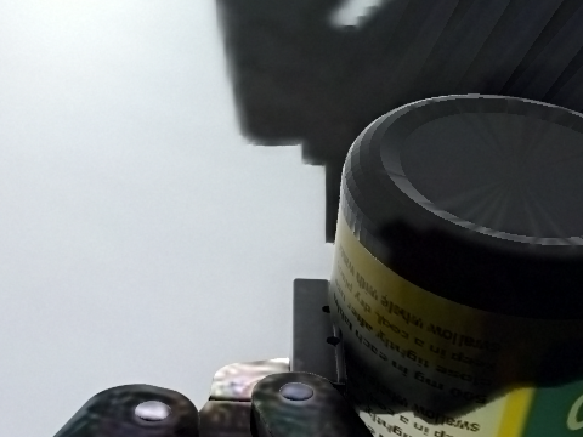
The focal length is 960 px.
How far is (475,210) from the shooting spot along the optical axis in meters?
0.130

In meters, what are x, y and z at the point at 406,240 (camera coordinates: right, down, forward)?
(0.015, 0.003, 0.125)

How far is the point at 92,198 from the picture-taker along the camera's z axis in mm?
186

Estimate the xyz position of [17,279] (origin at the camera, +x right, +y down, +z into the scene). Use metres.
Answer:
(-0.056, 0.013, 0.197)

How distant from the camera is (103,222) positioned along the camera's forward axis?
189 millimetres

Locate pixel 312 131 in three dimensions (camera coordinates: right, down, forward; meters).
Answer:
(0.004, -0.016, 0.178)

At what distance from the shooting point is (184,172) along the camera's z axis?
0.183m

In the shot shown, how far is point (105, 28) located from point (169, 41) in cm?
1.1

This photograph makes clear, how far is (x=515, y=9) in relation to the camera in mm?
166

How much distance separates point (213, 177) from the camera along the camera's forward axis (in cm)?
18.4

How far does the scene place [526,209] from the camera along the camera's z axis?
131mm

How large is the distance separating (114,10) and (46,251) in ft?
0.179

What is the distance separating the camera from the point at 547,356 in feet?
0.414

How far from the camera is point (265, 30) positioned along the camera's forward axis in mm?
167
